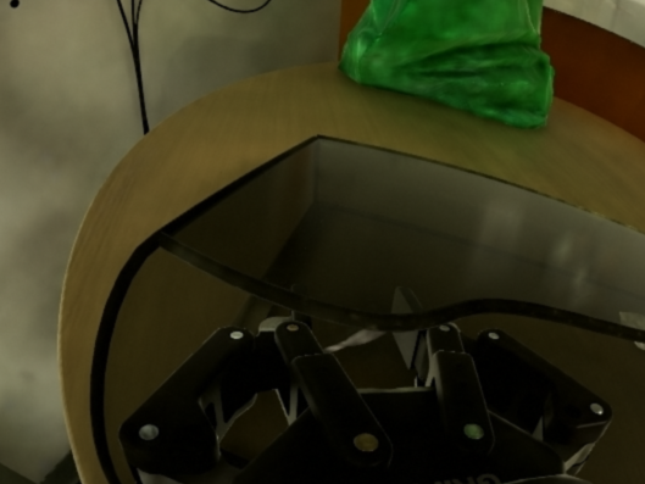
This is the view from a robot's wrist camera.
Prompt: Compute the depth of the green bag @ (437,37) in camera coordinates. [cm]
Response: 33.0 cm from the camera.

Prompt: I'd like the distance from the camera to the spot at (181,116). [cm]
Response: Depth: 38.4 cm.

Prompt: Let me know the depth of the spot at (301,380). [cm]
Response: The spot at (301,380) sits about 9.2 cm away.

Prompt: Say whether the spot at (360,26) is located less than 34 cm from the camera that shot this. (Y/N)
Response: N

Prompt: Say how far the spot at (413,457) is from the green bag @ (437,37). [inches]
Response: I get 14.9 in.

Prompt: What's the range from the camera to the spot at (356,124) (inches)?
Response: It's 14.7 in away.

